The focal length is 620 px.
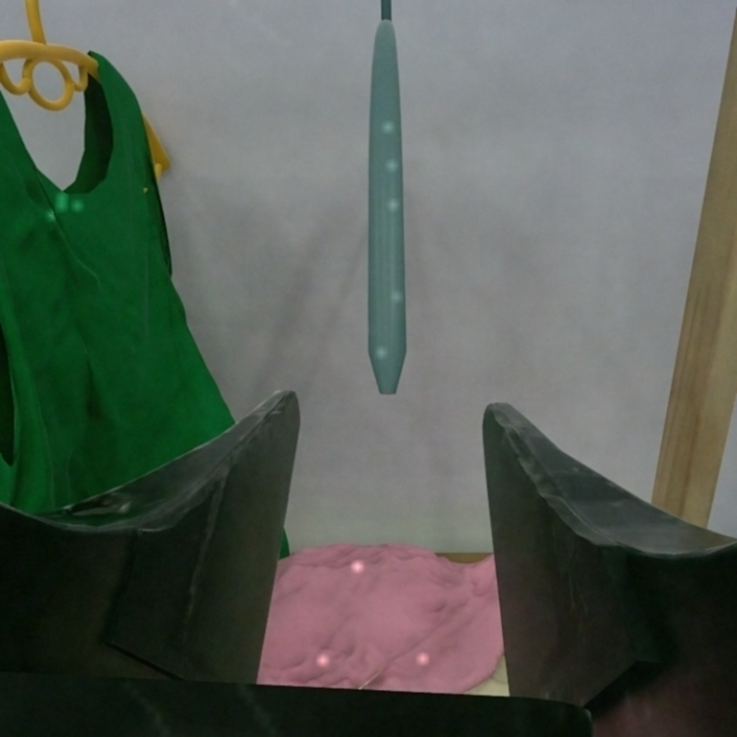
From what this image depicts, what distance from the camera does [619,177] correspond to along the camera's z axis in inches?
21.19

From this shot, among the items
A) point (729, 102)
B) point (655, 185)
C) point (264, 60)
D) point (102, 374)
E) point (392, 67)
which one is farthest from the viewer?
point (655, 185)

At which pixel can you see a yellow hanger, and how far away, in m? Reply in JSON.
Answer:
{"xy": [63, 53], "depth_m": 0.352}

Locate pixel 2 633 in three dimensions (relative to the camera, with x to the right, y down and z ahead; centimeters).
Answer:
(-2.7, 2.0, 4.6)

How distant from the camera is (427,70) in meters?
0.51

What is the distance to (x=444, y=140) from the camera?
20.80 inches

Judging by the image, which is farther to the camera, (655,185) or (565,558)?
(655,185)

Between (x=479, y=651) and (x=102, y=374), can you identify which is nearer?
(x=102, y=374)

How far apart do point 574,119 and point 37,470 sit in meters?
0.48

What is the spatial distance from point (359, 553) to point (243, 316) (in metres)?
0.25

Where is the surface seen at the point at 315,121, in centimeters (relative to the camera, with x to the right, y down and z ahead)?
(-4.5, -20.9, 52.3)

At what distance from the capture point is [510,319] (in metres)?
0.59

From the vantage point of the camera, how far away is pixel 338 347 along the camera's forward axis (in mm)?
605

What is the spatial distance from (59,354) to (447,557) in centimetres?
40.0

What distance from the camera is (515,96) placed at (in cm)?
51.4

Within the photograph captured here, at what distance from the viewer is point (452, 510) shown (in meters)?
0.68

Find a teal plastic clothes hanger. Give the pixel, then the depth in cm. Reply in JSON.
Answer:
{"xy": [389, 230], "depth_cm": 20.1}

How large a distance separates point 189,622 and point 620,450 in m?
0.64

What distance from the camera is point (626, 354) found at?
604 mm
